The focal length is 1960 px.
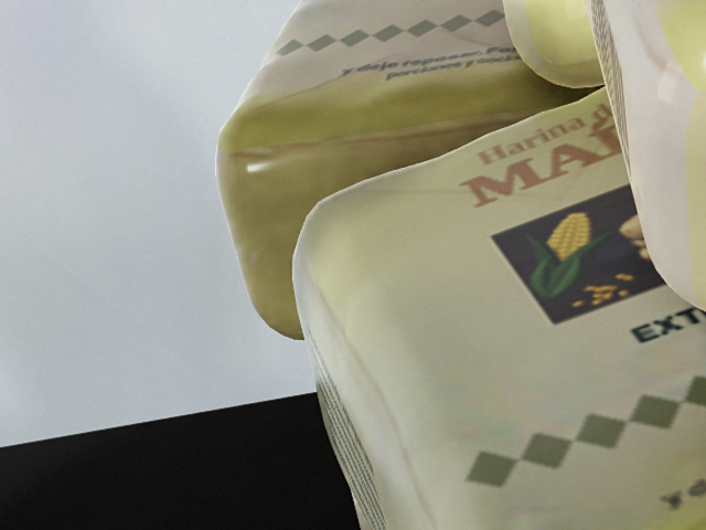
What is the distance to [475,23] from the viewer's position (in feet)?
1.59

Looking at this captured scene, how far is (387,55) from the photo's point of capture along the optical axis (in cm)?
47.9

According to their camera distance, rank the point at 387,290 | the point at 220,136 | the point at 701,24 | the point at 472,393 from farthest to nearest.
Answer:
the point at 220,136, the point at 387,290, the point at 472,393, the point at 701,24

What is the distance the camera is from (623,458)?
27.8 cm

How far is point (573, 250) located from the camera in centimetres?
33.7

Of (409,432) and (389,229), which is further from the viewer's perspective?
(389,229)

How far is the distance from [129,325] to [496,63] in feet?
1.50

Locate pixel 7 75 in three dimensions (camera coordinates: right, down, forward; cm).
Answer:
(-14.9, -8.1, 84.3)

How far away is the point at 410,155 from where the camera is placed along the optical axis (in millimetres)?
451

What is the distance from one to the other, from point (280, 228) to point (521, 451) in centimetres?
18.8

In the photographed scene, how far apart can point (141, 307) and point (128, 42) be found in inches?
4.93

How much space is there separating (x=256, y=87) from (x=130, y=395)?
0.44 m

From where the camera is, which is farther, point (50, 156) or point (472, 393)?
point (50, 156)

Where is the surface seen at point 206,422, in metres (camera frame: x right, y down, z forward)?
(-0.046, 0.049, 0.611)

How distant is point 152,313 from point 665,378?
1.996ft

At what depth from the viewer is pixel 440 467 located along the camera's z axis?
29.2cm

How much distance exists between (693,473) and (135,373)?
647 mm

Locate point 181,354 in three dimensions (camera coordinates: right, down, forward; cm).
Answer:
(-7.8, 4.1, 89.5)

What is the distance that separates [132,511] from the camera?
0.57 meters

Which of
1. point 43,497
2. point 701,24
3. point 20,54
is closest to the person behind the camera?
point 701,24

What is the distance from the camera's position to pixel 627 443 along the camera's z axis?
281mm

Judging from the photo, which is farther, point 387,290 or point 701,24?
point 387,290

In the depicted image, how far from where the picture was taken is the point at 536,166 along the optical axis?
37.0 centimetres
